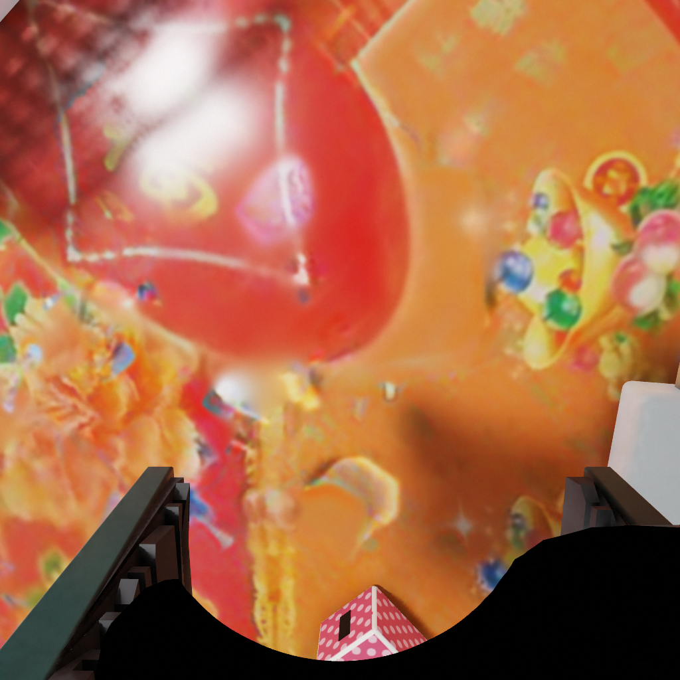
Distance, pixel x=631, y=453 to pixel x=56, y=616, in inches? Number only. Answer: 7.1
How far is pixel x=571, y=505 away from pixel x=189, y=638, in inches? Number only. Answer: 3.5
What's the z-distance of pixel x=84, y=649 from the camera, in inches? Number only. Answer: 2.4
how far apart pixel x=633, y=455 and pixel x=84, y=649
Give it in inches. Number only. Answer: 7.1
